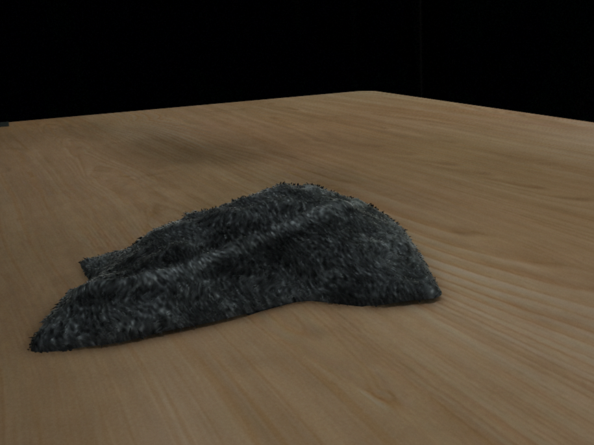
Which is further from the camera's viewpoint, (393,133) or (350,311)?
(393,133)

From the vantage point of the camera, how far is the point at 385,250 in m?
0.279

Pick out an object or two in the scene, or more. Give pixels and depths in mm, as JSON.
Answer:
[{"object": "grey cloth", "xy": [268, 260], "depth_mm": 270}]

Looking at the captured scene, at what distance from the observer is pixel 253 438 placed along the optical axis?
0.576 ft

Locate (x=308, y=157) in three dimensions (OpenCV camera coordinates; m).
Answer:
(0.009, -0.053, 0.528)

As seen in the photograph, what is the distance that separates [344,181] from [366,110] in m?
0.351

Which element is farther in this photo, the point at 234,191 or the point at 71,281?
the point at 234,191

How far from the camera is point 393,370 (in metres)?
0.208

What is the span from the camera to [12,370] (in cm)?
21.5

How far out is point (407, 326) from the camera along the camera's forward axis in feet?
0.775

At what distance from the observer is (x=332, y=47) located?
1873 millimetres

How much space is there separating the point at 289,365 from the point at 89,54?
66.05 inches

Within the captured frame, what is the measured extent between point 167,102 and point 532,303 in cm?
163.5

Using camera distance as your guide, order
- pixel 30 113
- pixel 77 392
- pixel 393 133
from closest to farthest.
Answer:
1. pixel 77 392
2. pixel 393 133
3. pixel 30 113

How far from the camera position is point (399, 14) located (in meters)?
1.900

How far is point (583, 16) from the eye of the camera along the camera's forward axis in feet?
5.737

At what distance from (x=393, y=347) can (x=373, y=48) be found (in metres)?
1.813

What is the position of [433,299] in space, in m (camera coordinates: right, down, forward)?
(0.055, 0.031, 0.258)
